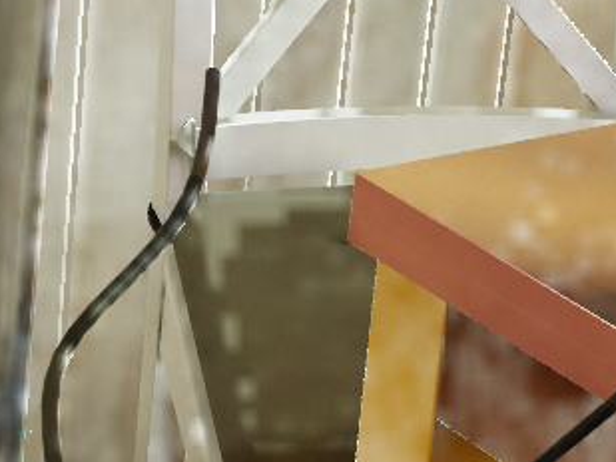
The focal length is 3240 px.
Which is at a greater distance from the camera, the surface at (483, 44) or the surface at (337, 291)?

the surface at (483, 44)

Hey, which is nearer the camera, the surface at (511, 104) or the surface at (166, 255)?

the surface at (166, 255)

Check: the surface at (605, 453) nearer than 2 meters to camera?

yes

